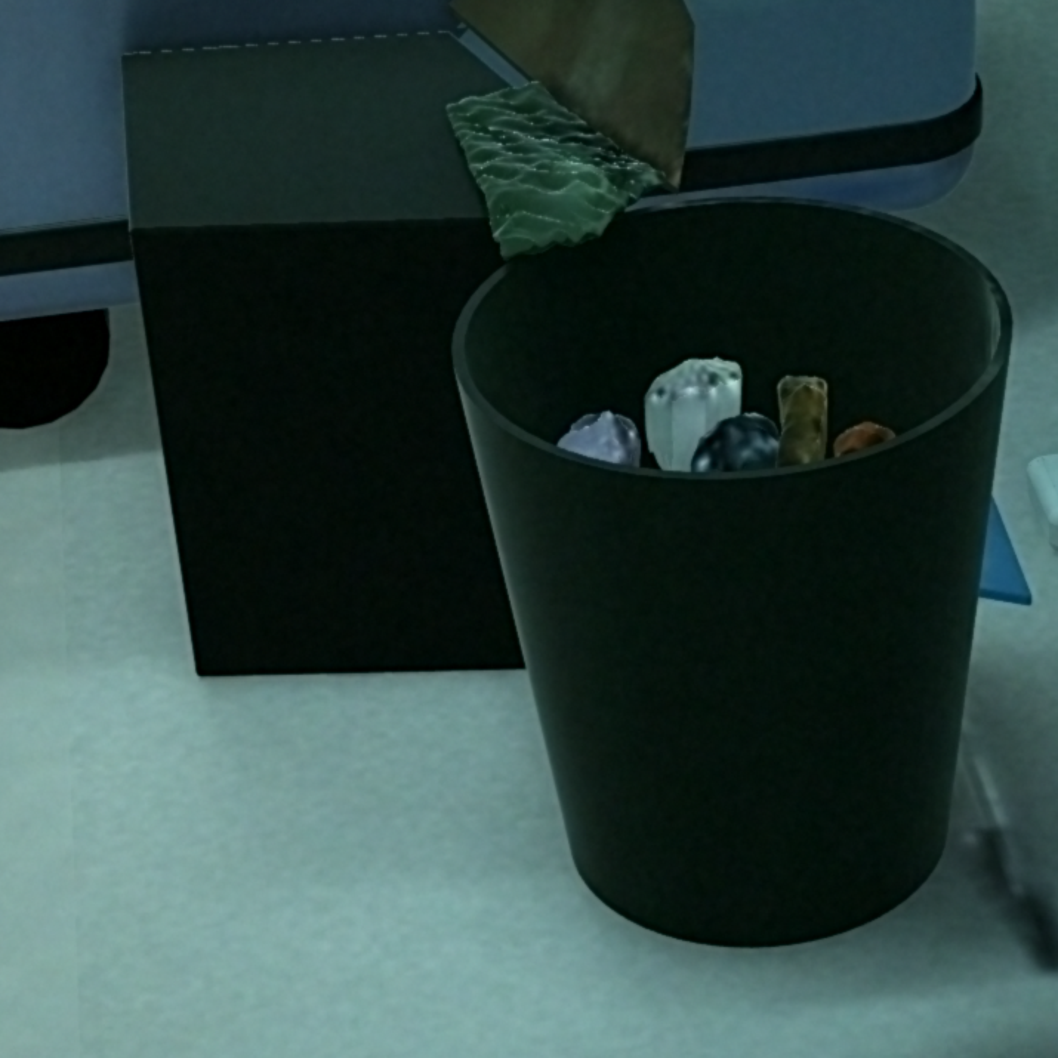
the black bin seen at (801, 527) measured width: 24 cm
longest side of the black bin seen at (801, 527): 37 cm
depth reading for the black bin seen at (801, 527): 172 cm
